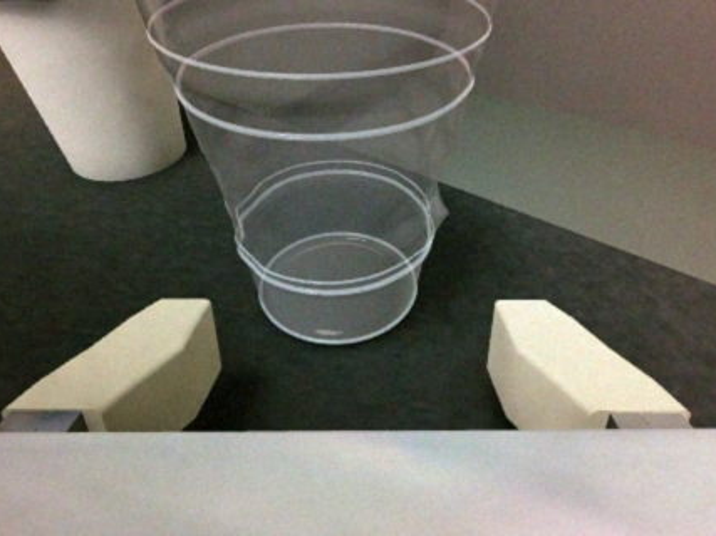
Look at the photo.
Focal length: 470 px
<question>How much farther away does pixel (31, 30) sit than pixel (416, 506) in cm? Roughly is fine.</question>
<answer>14 centimeters</answer>
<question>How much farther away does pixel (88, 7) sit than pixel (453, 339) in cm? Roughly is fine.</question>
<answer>3 centimeters</answer>
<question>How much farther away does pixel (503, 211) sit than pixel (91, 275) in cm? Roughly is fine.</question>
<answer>3 centimeters</answer>
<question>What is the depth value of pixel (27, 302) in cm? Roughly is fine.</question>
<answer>19 centimeters</answer>
